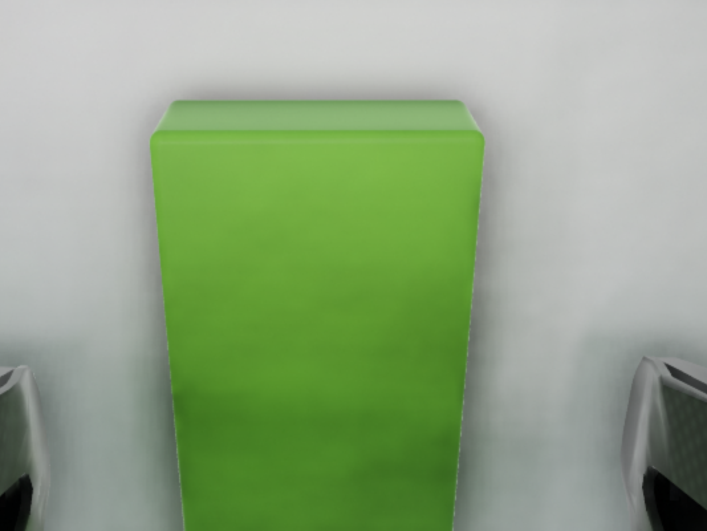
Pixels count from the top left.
What is the distance between the camera and the green block at (x=368, y=345)? Tell me briefly. Somewhere near 88mm.
the depth at the spot at pixel (x=597, y=421)? Answer in a sentence. Its depth is about 108mm.
Depth reading at the spot at pixel (x=387, y=284)? Answer in a sentence. I'd estimate 85mm.
In three-dimensional space, how far apart are the green block at (x=368, y=345) and the spot at pixel (x=163, y=406)? Tell me briefly. Somewhere around 31mm.
How much distance lies between the spot at pixel (x=124, y=377) and the spot at pixel (x=597, y=421), point to point? Tell me briefly. ~58mm
How far do you reckon the spot at pixel (x=360, y=303) is from the spot at pixel (x=701, y=275)? Answer in a sentence. They're about 42mm apart.
what depth is the spot at pixel (x=163, y=406) at
Tell me briefly. 105mm.
What distance separates the spot at pixel (x=92, y=136) from the camera? Tell me briefly. 90mm, roughly.
